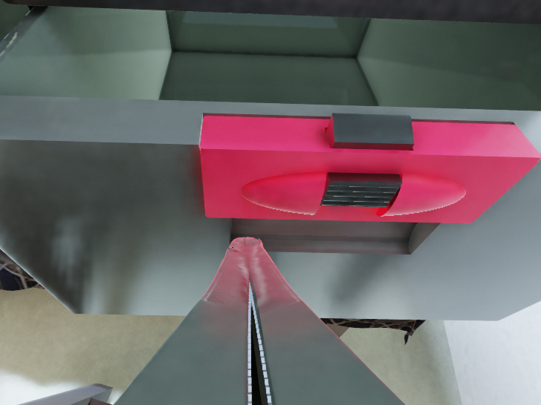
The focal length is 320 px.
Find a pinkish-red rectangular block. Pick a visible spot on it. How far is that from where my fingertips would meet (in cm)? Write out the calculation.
Where the fingertips would meet: pixel (245, 256), depth ≈ 9.5 cm
Pinkish-red rectangular block: pixel (270, 185), depth ≈ 10.0 cm
Ahead = object depth - fingertip depth = 10.0 - 9.5 = 0.5 cm
Right of the fingertips ≈ 0.8 cm
Down from the fingertips ≈ -2.1 cm
Distance = sqrt(ahead^2 + right^2 + down^2) = sqrt(0.5^2 + 0.8^2 + (-2.1)^2) = 2.3 cm
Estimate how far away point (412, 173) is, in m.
0.098
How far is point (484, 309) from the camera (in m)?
0.198
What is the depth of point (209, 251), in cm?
14.2
